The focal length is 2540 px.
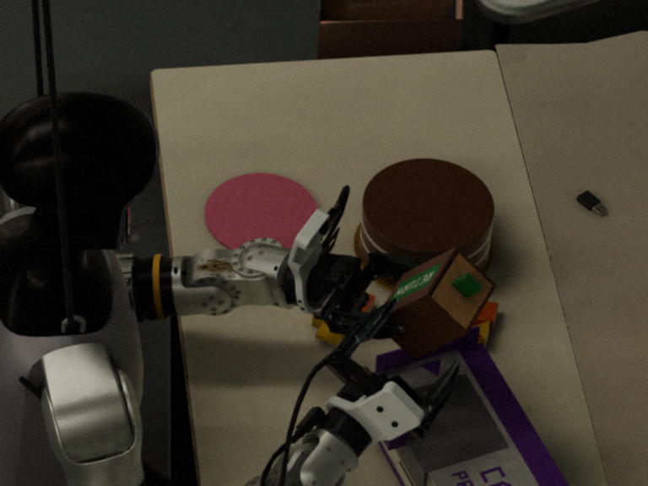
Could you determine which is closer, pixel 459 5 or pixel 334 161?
pixel 334 161

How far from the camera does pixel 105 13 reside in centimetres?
414.2

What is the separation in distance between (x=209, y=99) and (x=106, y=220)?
737 millimetres

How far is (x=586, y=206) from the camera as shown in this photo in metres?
2.79

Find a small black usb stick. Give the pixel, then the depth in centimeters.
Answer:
(594,202), 279.2 centimeters

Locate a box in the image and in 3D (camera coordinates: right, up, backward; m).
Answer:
(461, 288), at (0.129, -0.043, -2.393)

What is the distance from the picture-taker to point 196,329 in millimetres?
2649

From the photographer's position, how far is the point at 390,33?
3647mm

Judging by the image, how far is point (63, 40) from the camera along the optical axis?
13.422 feet

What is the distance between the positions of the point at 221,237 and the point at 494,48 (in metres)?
0.95

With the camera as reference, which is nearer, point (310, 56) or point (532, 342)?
point (532, 342)

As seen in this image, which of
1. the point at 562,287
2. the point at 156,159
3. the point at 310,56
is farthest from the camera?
the point at 310,56

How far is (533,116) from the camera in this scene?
2894mm

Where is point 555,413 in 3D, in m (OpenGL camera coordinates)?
(0.236, -0.174, -2.591)

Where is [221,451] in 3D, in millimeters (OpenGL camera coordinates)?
(-102, -209, -2538)

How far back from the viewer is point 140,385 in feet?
7.57

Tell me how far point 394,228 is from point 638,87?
0.43 metres

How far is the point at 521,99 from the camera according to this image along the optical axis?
2912 mm

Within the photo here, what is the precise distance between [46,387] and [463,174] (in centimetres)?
69.1
